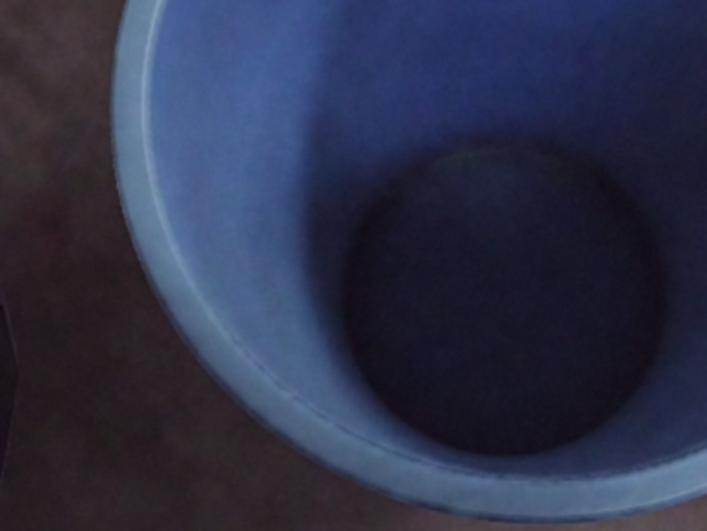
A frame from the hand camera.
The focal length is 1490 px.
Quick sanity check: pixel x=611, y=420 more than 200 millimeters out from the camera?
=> Yes
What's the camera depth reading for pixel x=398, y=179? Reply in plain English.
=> Along the camera's viewing axis, pixel x=398, y=179 is 252 millimeters out.
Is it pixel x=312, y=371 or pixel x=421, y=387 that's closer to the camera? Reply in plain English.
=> In the comparison between pixel x=312, y=371 and pixel x=421, y=387, the closer to the camera is pixel x=312, y=371.
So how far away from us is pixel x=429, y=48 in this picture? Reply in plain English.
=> The distance from the camera to pixel x=429, y=48 is 219 millimeters.
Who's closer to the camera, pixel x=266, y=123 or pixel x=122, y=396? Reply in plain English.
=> Of pixel x=266, y=123 and pixel x=122, y=396, the one in front from the camera's view is pixel x=266, y=123.
